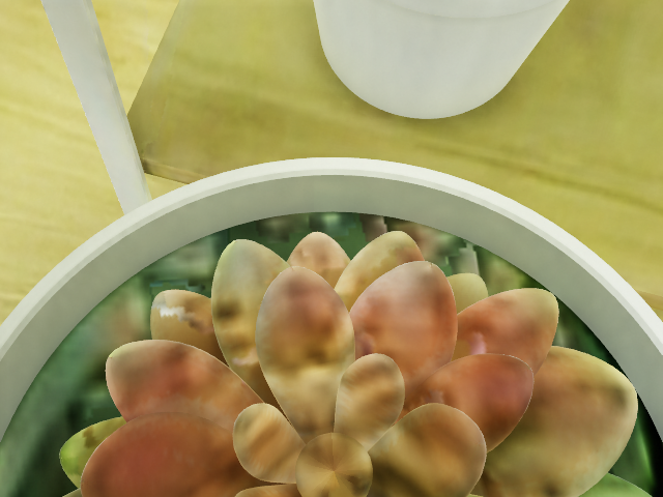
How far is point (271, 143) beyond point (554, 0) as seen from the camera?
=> ~2.2 in
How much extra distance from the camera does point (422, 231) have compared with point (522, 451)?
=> ~1.1 in
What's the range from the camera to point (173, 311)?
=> ~3.7 in
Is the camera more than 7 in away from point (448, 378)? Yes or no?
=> No
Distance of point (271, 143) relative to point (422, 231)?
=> ~5.5 in
